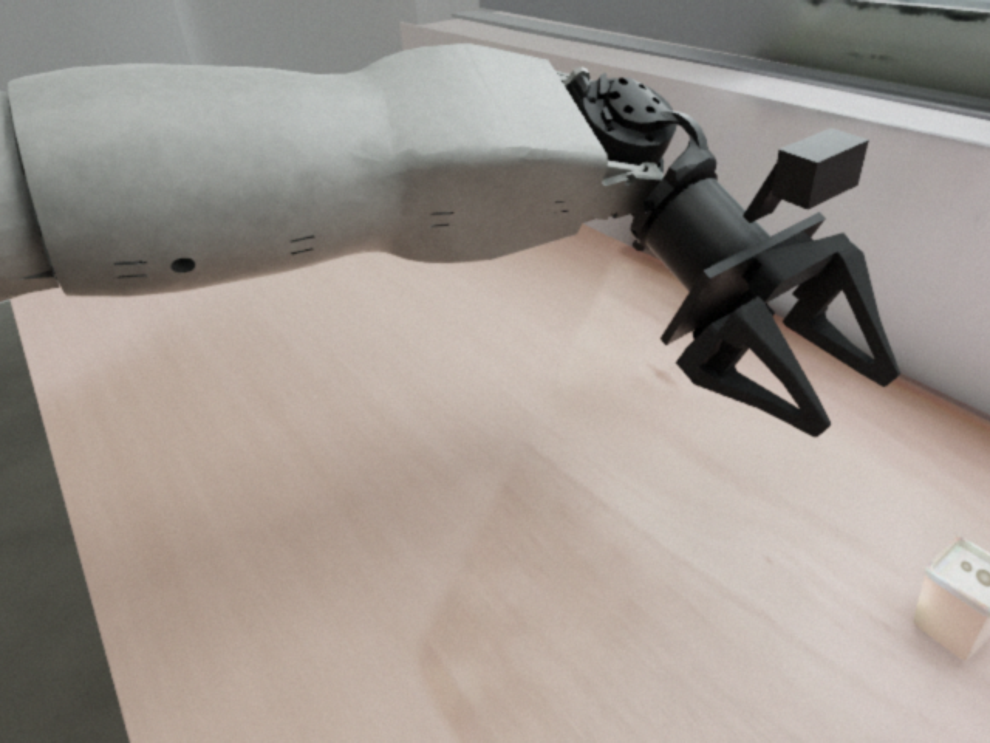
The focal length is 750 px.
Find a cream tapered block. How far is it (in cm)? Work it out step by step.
Position in the image: (978, 602)
Opposite edges: (935, 640), (989, 552)
Size in pixels = sqrt((989 - 935)**2 + (640 - 552)**2) = 103 px
Real size ~ 6.2 cm
Distance from the camera = focal length * real size / size in pixels = 750 * 6.2 / 103 = 45.1 cm
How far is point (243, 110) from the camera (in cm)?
33.5
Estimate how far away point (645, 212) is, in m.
0.444
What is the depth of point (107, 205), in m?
0.310
